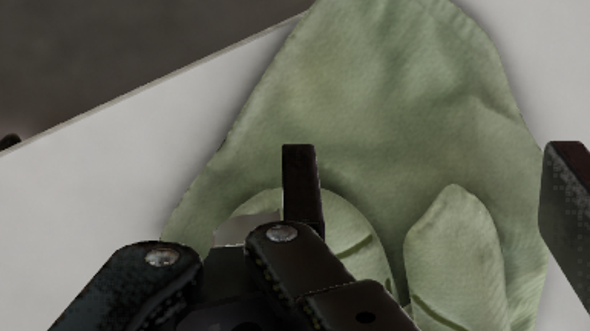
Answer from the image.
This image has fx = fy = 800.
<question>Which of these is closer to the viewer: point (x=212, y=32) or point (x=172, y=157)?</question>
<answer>Point (x=172, y=157)</answer>
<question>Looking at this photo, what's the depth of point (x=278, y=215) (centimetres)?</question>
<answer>14 centimeters</answer>
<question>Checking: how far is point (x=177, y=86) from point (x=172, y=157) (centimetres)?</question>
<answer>4 centimeters</answer>
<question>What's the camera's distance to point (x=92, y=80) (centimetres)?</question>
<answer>116 centimeters</answer>
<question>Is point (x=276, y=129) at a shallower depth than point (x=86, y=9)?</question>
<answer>Yes</answer>
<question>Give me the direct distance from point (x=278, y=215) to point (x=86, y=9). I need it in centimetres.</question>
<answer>106 centimeters</answer>
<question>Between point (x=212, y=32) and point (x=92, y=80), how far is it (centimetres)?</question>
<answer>19 centimeters</answer>
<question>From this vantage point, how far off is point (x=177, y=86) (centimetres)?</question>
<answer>43 centimeters</answer>
